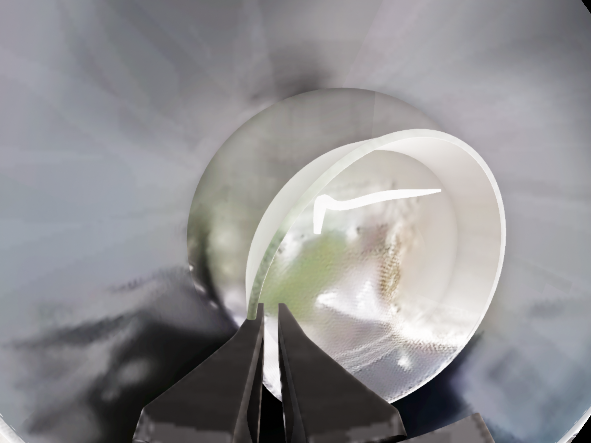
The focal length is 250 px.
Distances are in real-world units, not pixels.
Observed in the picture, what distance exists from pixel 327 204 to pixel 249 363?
0.053 meters

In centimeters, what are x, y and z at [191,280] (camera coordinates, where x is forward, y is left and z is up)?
(16.7, 7.4, -4.3)

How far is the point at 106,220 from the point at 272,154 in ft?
0.332

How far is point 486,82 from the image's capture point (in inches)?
3.36

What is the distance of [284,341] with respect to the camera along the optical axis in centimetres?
7.0

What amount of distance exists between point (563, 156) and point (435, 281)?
12.6 centimetres

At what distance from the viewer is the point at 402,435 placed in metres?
0.032

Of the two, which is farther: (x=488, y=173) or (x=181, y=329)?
(x=181, y=329)

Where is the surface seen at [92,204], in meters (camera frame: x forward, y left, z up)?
(0.071, 0.074, 0.006)

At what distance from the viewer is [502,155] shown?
117mm

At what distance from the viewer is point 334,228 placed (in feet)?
0.431

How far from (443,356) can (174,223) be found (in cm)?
21.2

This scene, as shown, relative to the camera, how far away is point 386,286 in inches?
6.03

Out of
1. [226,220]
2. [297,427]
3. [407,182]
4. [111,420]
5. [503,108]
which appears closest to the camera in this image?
[297,427]

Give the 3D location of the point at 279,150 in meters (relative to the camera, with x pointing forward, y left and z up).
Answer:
(0.150, 0.010, 0.043)

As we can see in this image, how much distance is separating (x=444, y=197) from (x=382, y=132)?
2.41 inches

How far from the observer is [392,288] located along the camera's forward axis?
0.510 feet

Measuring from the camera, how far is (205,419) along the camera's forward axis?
3.5cm

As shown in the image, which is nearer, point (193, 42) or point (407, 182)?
point (193, 42)

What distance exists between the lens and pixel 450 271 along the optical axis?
6.77 inches

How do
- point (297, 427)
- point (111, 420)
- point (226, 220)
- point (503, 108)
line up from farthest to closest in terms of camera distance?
point (226, 220)
point (503, 108)
point (111, 420)
point (297, 427)

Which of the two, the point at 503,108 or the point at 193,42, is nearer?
the point at 193,42

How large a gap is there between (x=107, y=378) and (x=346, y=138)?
186 millimetres
